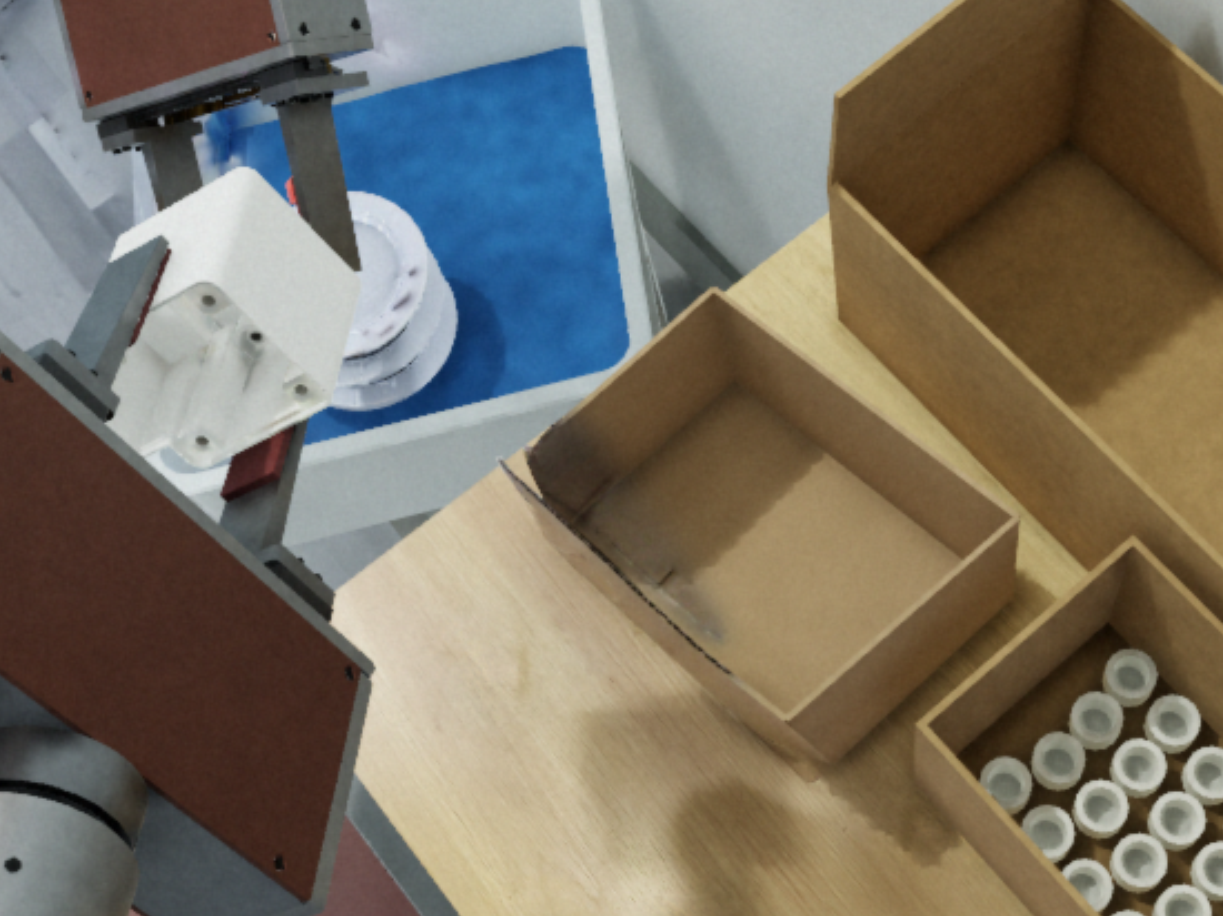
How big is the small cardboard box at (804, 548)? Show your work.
Physical size: about 18.0 cm
Edge pixels: (613, 373), (936, 669)
Size in pixels = sqrt((936 - 613)^2 + (669 - 373)^2) = 438 px
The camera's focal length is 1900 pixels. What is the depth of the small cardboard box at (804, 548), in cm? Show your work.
Depth = focal length * physical size / size in pixels = 1900 * 18.0 / 438 = 78.1 cm
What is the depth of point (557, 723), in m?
0.815
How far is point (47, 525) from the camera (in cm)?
45.8
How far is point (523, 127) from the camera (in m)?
1.397
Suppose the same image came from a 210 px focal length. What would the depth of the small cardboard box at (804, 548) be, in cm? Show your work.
Depth = focal length * physical size / size in pixels = 210 * 18.0 / 438 = 8.6 cm
